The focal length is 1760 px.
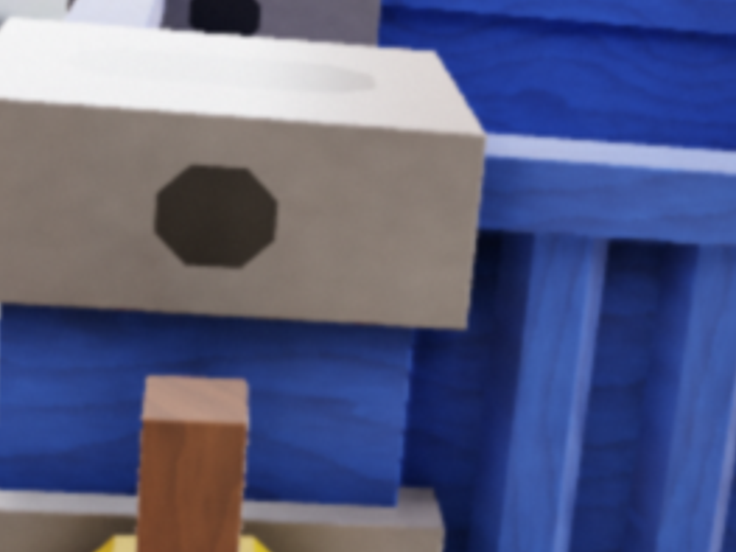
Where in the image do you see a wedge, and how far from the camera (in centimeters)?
(188, 449), 20.2 centimeters

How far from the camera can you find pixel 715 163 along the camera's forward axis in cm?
23.5

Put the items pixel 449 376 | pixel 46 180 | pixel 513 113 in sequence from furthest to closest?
pixel 513 113, pixel 449 376, pixel 46 180

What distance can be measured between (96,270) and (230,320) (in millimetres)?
20

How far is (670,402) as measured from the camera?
24.2 centimetres

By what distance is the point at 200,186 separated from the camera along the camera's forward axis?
22.0cm

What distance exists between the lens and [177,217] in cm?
22.0

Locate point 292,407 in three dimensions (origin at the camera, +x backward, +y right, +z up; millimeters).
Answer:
(-235, -10, -18)

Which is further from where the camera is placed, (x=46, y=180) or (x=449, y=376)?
(x=449, y=376)

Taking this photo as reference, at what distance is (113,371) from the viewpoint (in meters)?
0.232

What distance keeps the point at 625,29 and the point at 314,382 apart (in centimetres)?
21.9

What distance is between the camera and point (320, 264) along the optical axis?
224mm

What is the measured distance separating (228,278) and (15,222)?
2.7 cm

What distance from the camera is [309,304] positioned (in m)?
0.225

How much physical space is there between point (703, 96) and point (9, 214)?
9.99 inches

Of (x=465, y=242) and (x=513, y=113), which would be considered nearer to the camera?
(x=465, y=242)

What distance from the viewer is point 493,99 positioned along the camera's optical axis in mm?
432

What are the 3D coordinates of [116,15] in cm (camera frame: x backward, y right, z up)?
(-30.7, -4.4, 4.5)
